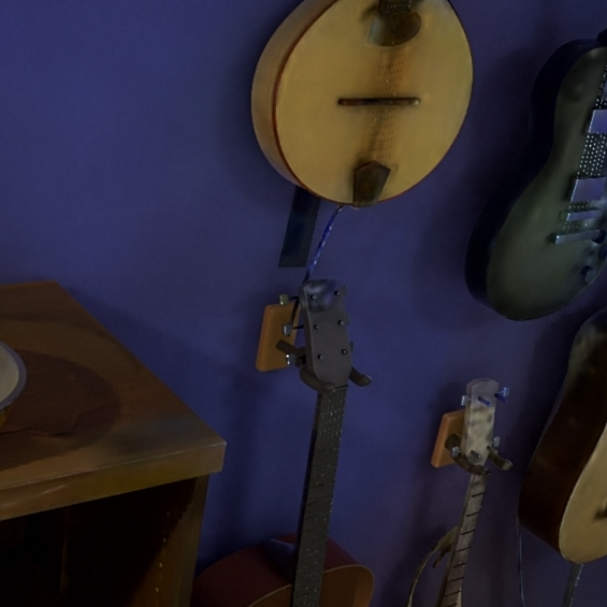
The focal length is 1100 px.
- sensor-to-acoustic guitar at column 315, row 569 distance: 1.63 metres
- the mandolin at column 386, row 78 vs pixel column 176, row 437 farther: The mandolin at column 386, row 78
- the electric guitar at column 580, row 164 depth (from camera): 1.63 metres
